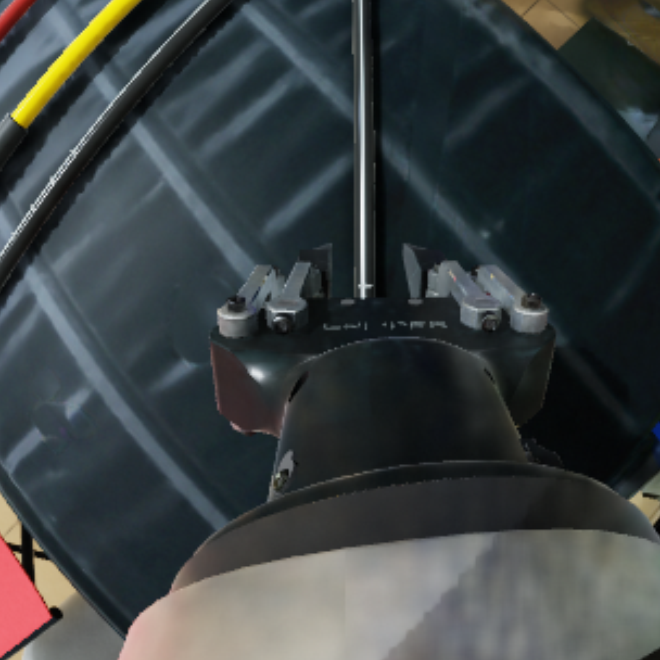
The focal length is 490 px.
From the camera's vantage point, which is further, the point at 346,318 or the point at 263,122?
the point at 263,122

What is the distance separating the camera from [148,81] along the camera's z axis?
0.29 meters

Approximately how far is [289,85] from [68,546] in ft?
1.23

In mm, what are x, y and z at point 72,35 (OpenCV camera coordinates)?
(-212, -226, 301)

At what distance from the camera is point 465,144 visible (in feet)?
0.97

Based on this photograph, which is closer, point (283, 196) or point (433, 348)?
point (433, 348)

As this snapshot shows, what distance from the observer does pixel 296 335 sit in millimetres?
125

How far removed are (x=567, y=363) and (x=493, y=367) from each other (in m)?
0.23

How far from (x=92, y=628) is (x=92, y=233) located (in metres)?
0.61

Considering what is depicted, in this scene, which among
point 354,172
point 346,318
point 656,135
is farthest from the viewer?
point 656,135

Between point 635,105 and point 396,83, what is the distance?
2.455ft

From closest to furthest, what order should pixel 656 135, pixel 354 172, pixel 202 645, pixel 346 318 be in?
pixel 202 645, pixel 346 318, pixel 354 172, pixel 656 135

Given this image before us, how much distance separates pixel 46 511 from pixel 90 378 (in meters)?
0.12

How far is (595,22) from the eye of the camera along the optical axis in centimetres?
73.6

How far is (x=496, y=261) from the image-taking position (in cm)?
29.8

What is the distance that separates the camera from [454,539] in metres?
0.04

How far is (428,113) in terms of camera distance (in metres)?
0.30

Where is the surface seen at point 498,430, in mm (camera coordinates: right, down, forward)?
(27, 17, 74)

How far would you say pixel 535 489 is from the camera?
0.144 feet

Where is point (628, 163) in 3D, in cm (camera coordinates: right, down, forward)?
(22.0, -11.1, 29.4)

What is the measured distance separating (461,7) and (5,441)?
0.48 metres

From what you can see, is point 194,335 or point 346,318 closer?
point 346,318

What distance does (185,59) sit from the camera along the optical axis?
0.30m
